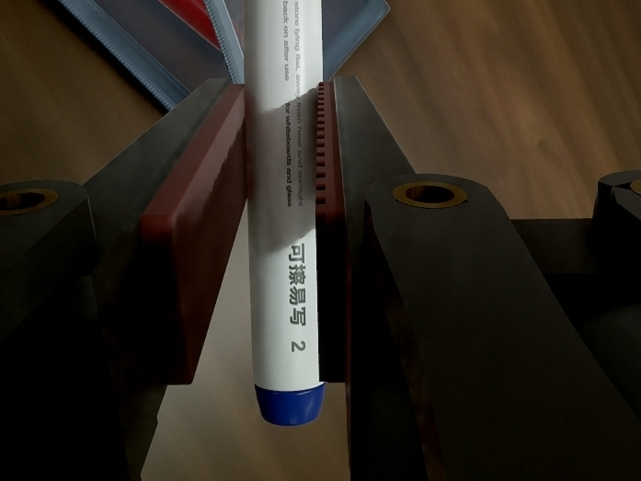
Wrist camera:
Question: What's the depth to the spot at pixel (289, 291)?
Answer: 0.123 m

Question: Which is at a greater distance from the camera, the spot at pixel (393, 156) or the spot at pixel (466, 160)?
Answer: the spot at pixel (466, 160)

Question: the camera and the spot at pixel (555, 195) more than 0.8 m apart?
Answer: no

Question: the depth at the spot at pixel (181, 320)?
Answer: 0.068 m

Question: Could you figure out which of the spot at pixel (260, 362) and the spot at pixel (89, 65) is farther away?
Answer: the spot at pixel (89, 65)

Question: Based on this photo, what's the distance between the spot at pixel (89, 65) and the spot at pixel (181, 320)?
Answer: 0.211 m

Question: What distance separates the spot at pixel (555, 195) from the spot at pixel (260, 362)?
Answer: 0.289 m

